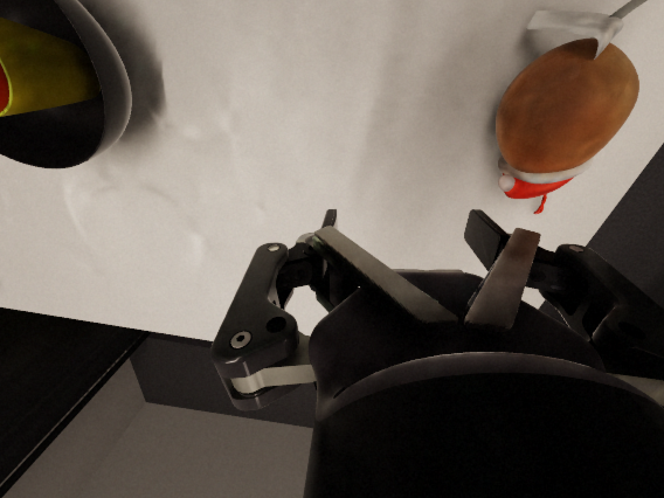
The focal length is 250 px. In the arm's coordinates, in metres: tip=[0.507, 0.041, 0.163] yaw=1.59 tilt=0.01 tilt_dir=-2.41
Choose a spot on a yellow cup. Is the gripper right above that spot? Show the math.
Yellow cup: at (56, 63)
Going straight down, the gripper lands at: (384, 164)
Offset right in the image ≈ -0.293 m
Offset up in the image ≈ 0.099 m
Image right, in the arm's axes = (cos(yaw), sin(yaw)) = (cos(1.59), sin(1.59)) = (-0.019, 1.000)
Image up, in the arm's axes = (-sin(yaw), cos(yaw)) = (-1.000, -0.019)
Move = offset right · image right + offset up · image up = -0.293 · (-0.019, 1.000) + 0.099 · (-1.000, -0.019) = (-0.093, -0.295) m
Target = tip + move = (0.507, 0.041) + (-0.093, -0.295) = (0.414, -0.254) m
Distance to move = √((-0.093)² + (-0.295)²) = 0.309 m
Lined up (within 0.02 m)? 0.309 ≥ 0.02, so no
